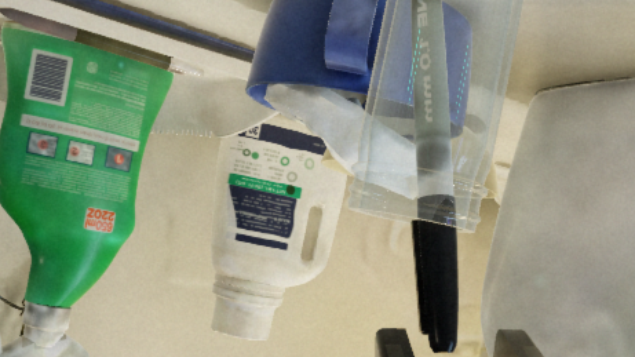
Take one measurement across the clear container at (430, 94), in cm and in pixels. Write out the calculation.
True size ≈ 4.3 cm
Opposite edges: (370, 83), (502, 109)
Size in the image = sqrt((502 - 370)^2 + (109 - 83)^2) = 135 px
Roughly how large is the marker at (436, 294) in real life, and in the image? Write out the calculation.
True size ≈ 4.0 cm
Opposite edges: (433, 222), (439, 352)
Size in the image = sqrt((439 - 433)^2 + (352 - 222)^2) = 130 px
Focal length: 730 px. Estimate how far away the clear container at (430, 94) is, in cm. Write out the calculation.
Distance from the camera = focal length * true size / size in the image = 730 * 4.3 / 135 = 23.3 cm
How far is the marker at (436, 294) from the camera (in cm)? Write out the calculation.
Distance from the camera = focal length * true size / size in the image = 730 * 4.0 / 130 = 22.5 cm
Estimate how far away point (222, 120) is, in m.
0.597
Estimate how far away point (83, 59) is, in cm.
51.8
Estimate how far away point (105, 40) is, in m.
0.495
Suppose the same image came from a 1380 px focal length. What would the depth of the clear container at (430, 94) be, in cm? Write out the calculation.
Distance from the camera = focal length * true size / size in the image = 1380 * 4.3 / 135 = 44.0 cm
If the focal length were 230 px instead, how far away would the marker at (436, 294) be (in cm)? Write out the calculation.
Distance from the camera = focal length * true size / size in the image = 230 * 4.0 / 130 = 7.1 cm
